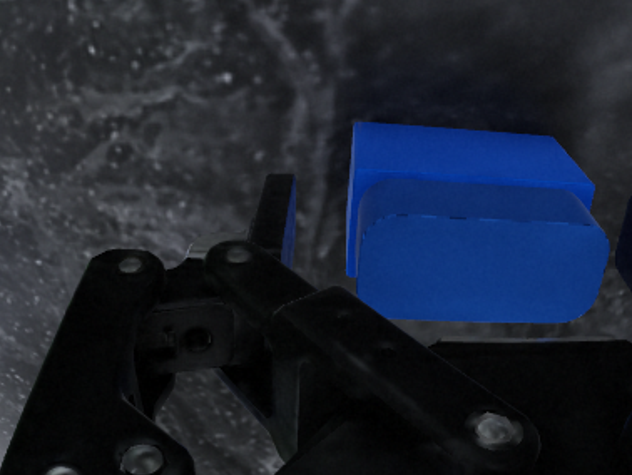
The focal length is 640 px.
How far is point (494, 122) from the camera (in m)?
0.19
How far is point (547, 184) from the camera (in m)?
0.16
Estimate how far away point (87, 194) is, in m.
0.20
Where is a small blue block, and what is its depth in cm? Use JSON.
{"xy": [405, 204], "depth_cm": 14.2}
